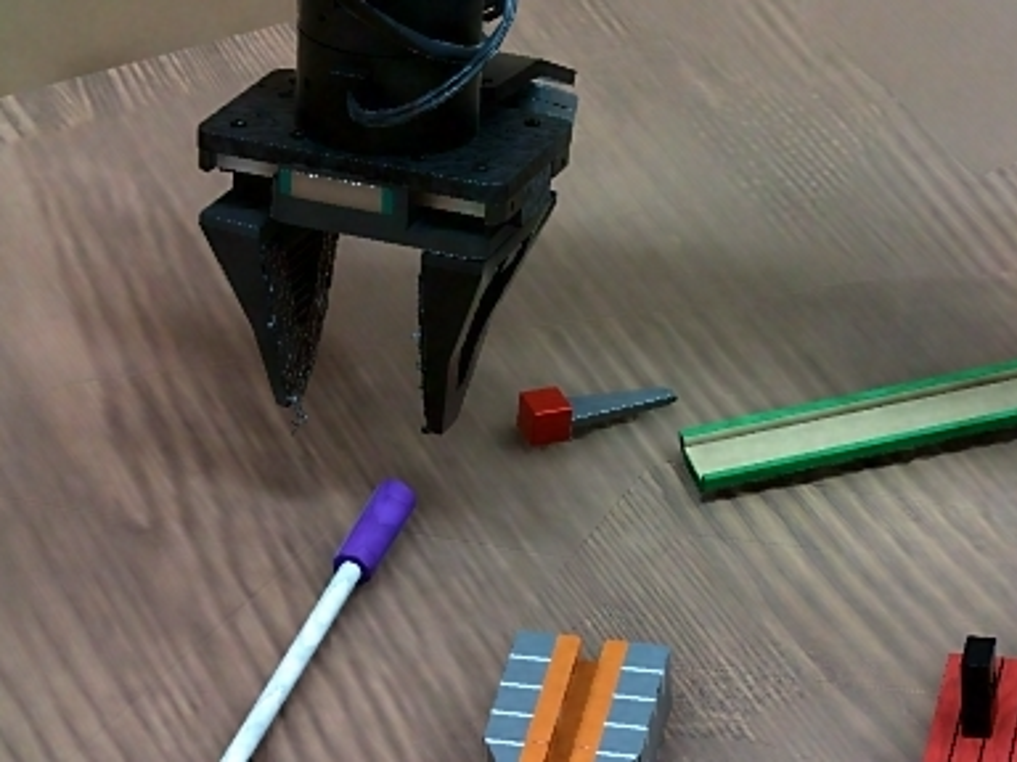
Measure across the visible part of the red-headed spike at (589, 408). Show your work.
Physical span ≈ 5.7 cm
Edges: (516, 421), (677, 394)
Span in pixels = √((677 − 516)² + (421 − 394)²) = 163 px
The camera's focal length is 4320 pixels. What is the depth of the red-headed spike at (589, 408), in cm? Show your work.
Depth = focal length × physical span / span in pixels = 4320 × 5.7 / 163 = 151.1 cm
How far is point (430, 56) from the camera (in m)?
1.29
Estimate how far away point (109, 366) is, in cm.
148.6
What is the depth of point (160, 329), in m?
1.50
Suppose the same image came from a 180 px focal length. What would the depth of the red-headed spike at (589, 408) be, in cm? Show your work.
Depth = focal length × physical span / span in pixels = 180 × 5.7 / 163 = 6.3 cm
